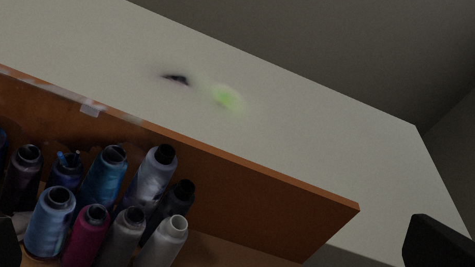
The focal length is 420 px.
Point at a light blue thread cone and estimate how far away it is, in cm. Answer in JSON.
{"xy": [54, 221], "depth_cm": 55.8}
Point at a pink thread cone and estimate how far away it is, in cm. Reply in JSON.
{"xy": [87, 234], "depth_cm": 55.7}
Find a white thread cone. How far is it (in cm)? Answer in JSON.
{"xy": [169, 236], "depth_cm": 59.7}
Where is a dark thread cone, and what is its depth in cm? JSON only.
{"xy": [23, 179], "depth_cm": 58.3}
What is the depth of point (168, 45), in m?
1.087
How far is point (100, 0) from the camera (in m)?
1.104
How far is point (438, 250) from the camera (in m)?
0.092
